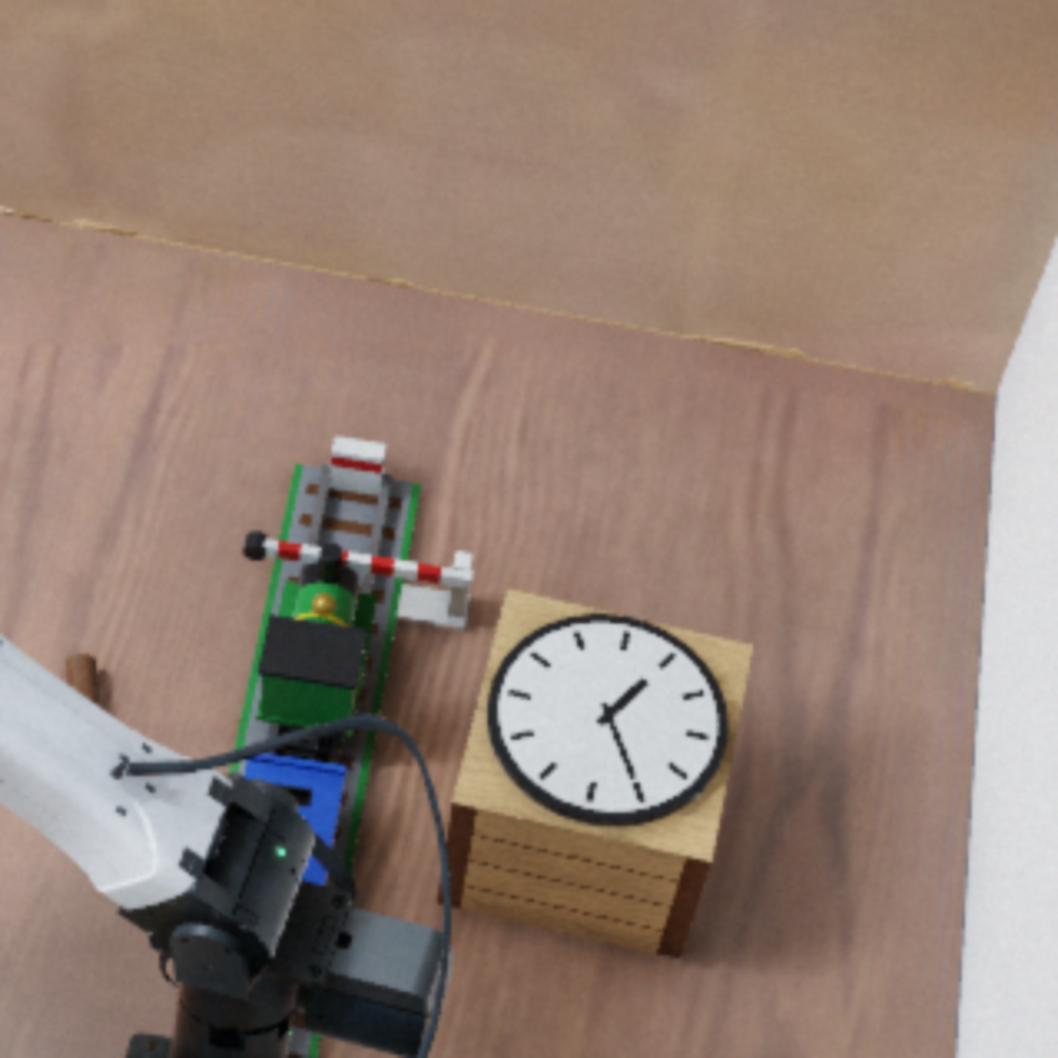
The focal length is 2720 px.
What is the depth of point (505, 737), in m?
1.484
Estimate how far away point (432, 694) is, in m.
1.642
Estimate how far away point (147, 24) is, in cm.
164.3
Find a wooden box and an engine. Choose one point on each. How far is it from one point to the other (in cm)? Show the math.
Wooden box: at (595, 877), depth ≈ 150.5 cm
Engine: at (310, 668), depth ≈ 153.3 cm
Difference across the image ≈ 19.9 cm
Depth difference = 153.3 - 150.5 = 2.8 cm
Total distance = sqrt(difference across the image^2 + depth difference^2) = sqrt(19.9^2 + 2.8^2) = 20.1 cm
